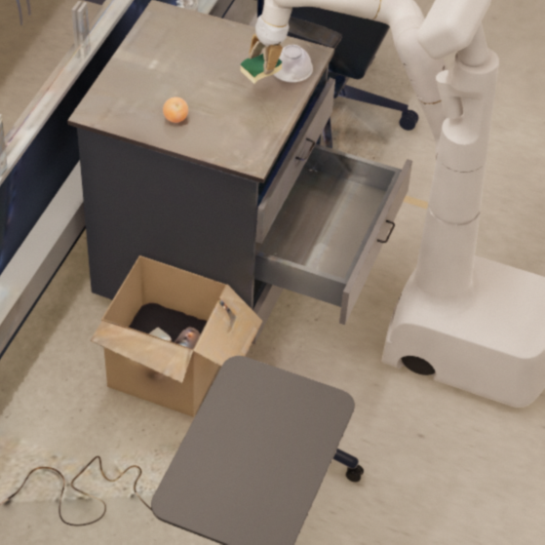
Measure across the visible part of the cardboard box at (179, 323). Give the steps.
Actual size ≈ 45.1 cm
Edge pixels: (142, 399), (203, 276)
Size in pixels = √((203 - 142)² + (399 - 276)²) = 137 px
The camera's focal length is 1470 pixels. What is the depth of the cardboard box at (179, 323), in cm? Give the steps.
Distance = focal length × actual size / size in pixels = 1470 × 45.1 / 137 = 483.9 cm
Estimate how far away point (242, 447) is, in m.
3.848
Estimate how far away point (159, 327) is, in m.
4.728
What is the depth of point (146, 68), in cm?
450.5
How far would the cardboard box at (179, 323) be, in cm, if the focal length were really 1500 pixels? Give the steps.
Distance = focal length × actual size / size in pixels = 1500 × 45.1 / 137 = 493.8 cm
